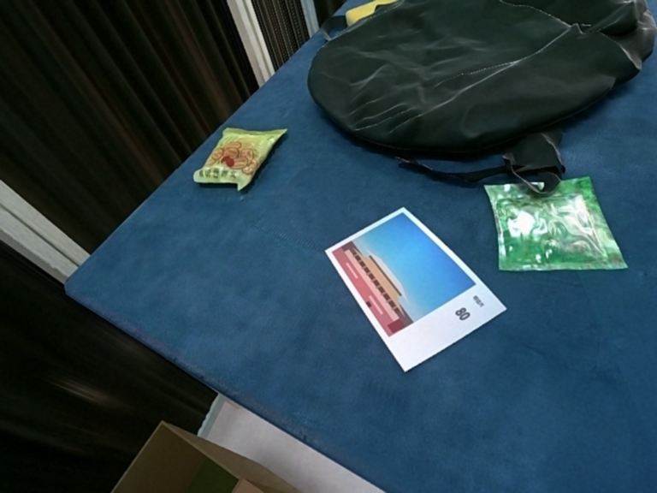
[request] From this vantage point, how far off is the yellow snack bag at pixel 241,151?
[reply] That's 456 millimetres.
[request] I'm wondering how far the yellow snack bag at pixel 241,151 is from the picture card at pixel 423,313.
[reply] I get 300 millimetres.
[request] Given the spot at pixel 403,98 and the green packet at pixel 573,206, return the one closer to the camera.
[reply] The green packet at pixel 573,206 sits closer.
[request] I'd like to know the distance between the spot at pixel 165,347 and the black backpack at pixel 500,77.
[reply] That's roughly 420 millimetres.
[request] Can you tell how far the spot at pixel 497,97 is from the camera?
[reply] Maybe 367 millimetres.
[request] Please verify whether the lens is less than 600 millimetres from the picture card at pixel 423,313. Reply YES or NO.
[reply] YES.
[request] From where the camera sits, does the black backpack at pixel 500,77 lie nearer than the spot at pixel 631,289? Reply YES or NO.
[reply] NO.
